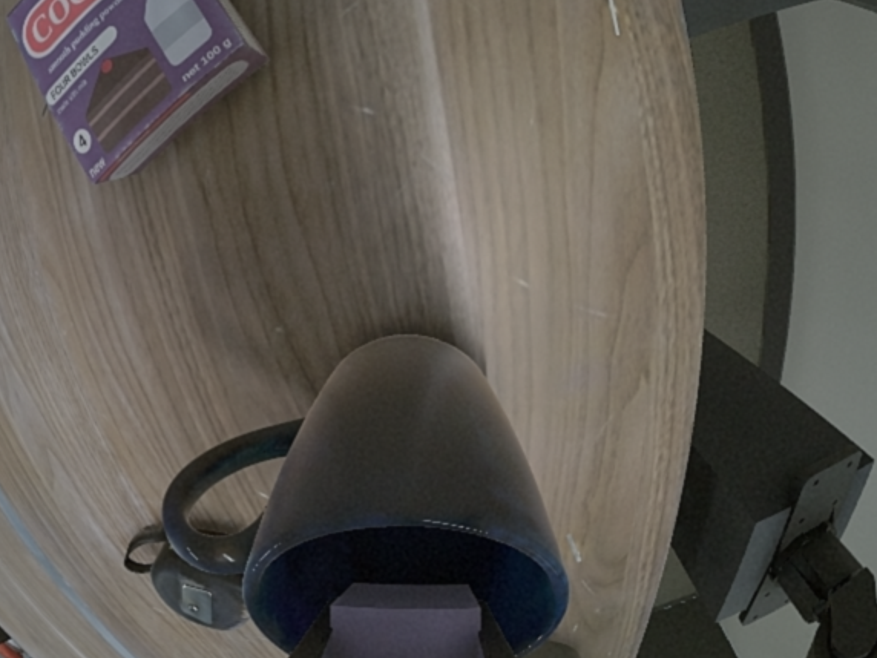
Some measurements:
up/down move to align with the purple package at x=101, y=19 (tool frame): 17.2 cm up
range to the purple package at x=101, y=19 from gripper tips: 20.4 cm
